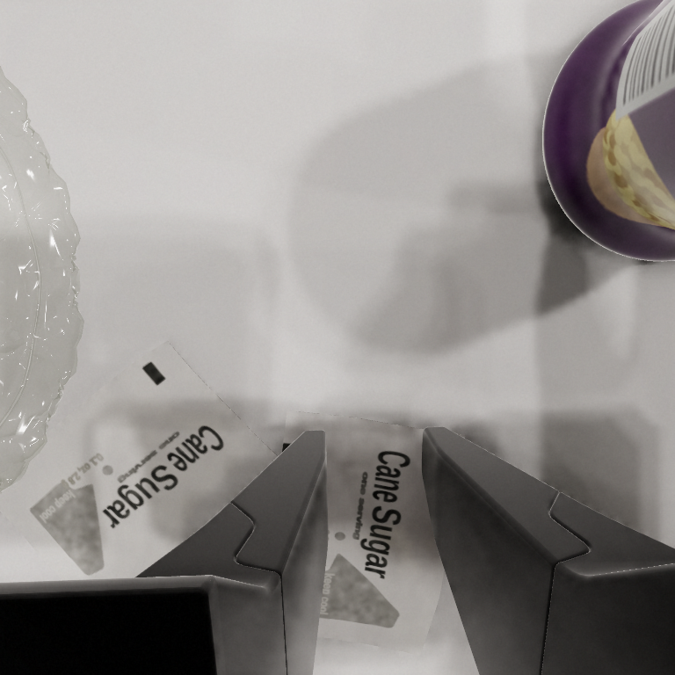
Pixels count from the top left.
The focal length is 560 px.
[INFO] the surface at (107, 560) depth from viewpoint: 5 inches
[INFO] the surface at (308, 434) depth from viewpoint: 4 inches
[INFO] the surface at (648, 314) depth from viewpoint: 5 inches
